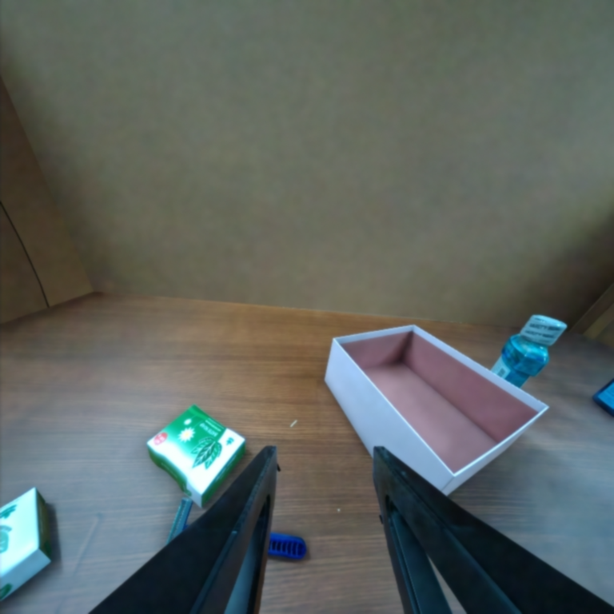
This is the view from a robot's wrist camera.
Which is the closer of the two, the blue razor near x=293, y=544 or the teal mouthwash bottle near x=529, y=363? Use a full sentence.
Of the blue razor near x=293, y=544 and the teal mouthwash bottle near x=529, y=363, the camera is closer to the blue razor.
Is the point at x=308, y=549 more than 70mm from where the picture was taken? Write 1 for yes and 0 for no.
1
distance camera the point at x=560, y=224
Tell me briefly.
The point at x=560, y=224 appears at a camera distance of 499mm.
